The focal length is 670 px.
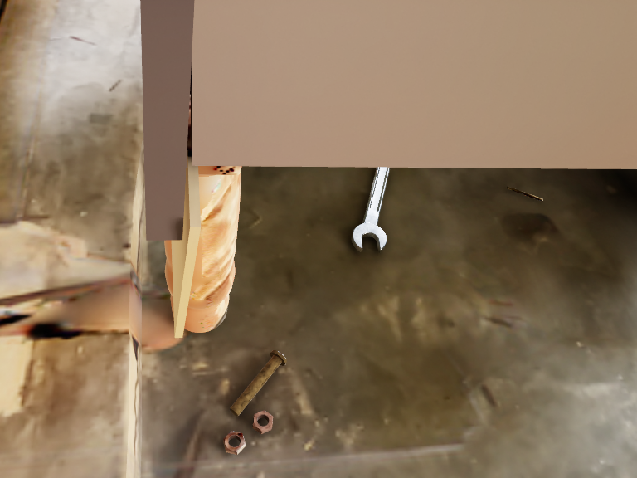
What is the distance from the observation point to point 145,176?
234mm

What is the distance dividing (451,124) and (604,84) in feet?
0.179

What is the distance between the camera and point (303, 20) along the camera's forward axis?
19.9 centimetres

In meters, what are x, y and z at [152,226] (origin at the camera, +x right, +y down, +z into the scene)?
(-0.064, -0.005, 0.258)

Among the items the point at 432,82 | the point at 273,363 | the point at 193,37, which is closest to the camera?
the point at 193,37

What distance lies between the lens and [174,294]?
354mm

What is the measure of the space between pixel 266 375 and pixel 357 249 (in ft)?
0.557

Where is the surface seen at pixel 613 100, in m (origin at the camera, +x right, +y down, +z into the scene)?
(0.108, -0.051, 0.247)

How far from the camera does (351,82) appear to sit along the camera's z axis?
0.734 feet

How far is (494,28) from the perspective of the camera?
21.0 cm

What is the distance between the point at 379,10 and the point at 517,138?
0.292ft

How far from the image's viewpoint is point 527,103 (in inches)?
9.55

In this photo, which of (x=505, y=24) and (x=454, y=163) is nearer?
(x=505, y=24)

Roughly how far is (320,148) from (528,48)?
8.0cm

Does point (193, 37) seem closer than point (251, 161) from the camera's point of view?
Yes

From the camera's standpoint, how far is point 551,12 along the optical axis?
0.207 meters

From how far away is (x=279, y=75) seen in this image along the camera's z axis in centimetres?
21.7
